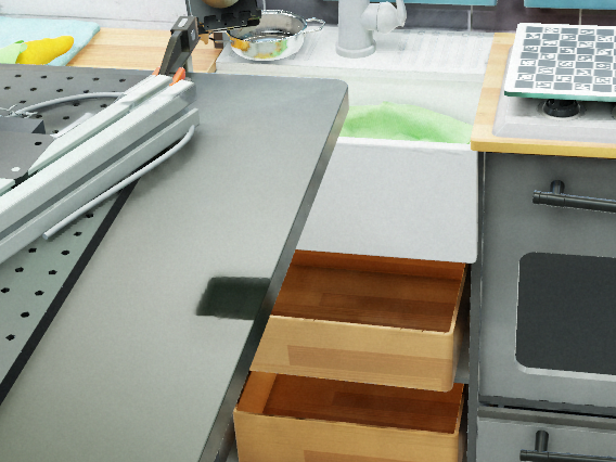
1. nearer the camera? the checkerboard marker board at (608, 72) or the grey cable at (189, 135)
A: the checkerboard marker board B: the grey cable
B
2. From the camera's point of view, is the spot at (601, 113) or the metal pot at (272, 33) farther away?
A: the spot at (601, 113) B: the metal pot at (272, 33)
B
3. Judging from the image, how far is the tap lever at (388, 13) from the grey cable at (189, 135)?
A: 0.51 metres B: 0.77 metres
A
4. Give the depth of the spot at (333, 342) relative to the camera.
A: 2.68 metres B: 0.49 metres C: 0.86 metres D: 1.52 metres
D
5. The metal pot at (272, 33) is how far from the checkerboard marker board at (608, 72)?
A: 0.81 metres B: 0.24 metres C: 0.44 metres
C
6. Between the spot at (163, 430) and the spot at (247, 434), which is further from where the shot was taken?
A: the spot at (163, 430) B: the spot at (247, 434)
B
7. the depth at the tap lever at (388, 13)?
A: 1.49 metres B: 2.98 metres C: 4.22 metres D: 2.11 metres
A
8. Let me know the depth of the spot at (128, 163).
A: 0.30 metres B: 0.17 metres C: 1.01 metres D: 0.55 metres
C
